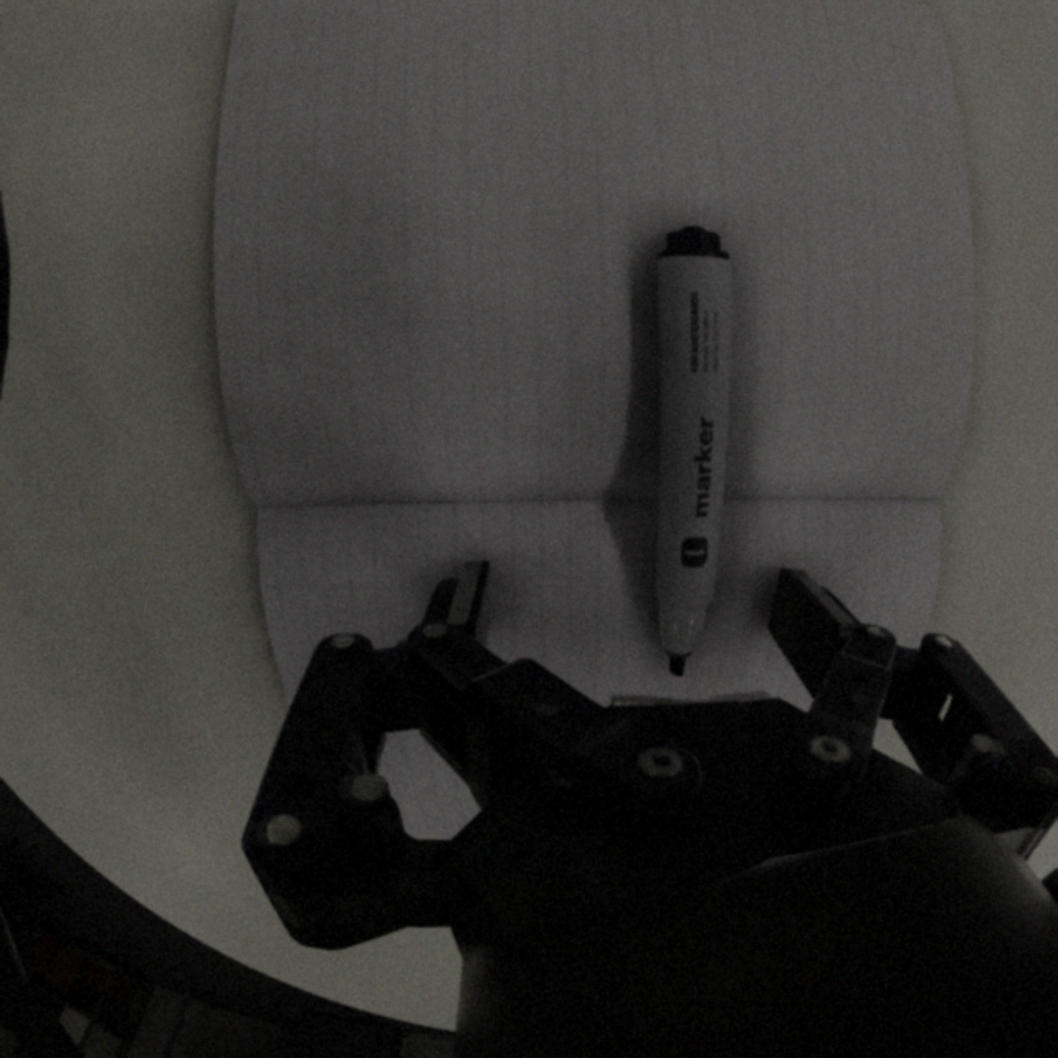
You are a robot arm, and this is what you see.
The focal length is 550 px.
[request] Am I right that the white marker at pixel (700, 465) is wider than 3 centimetres?
[reply] No.
[request] distance camera the white marker at pixel (700, 465)
A rough figure will do.
[reply] Around 13 centimetres.
